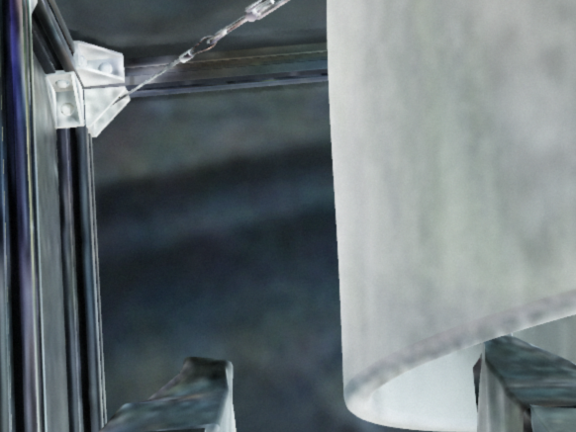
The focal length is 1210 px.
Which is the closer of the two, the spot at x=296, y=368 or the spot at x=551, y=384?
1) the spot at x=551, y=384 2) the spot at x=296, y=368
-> 1) the spot at x=551, y=384
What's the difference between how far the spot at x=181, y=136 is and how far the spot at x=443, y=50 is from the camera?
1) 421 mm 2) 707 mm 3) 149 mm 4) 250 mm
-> 2) 707 mm
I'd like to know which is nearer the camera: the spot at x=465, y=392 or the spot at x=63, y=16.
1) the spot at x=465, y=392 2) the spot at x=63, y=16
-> 1) the spot at x=465, y=392
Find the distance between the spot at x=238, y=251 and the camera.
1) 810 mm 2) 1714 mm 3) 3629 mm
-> 1) 810 mm
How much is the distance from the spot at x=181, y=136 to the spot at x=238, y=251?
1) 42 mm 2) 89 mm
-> 2) 89 mm
